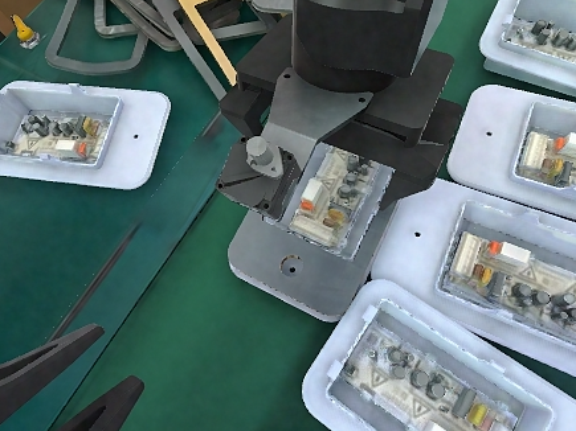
- distance camera to the white housing located at <554, 311>: 11.0 inches
- farther from camera (pixel <285, 234> vs pixel <478, 24>): pixel <478, 24>
- the gasket located at <141, 42> to pixel <503, 29> dist: 13.9 inches
- lens-to-pixel <503, 29> distance: 13.7 inches
- depth to the gasket located at <141, 42>: 15.7 inches
- pixel <146, 33> camera distance: 15.9 inches
